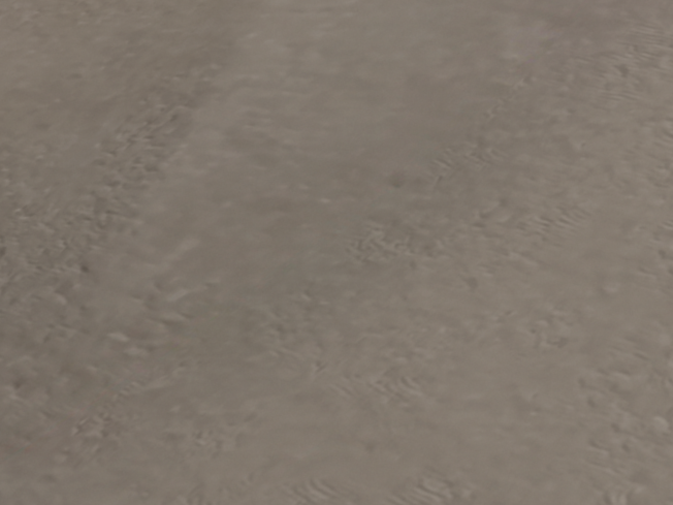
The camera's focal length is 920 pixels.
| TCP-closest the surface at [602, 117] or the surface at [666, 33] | the surface at [602, 117] |
